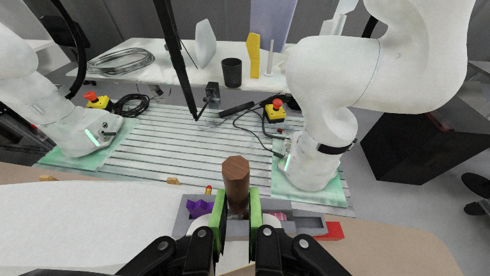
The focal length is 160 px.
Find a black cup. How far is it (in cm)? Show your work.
Pixel: (231, 64)
Edge pixels: (231, 57), (231, 88)
Size in the image = 88 - 57 = 31 px
Physical size: about 13.5 cm
Distance from the camera = focal length * physical size / size in the image = 160 * 13.5 / 31 = 69.7 cm
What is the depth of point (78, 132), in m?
0.532
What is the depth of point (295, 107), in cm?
193.1
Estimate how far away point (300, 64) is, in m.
0.261
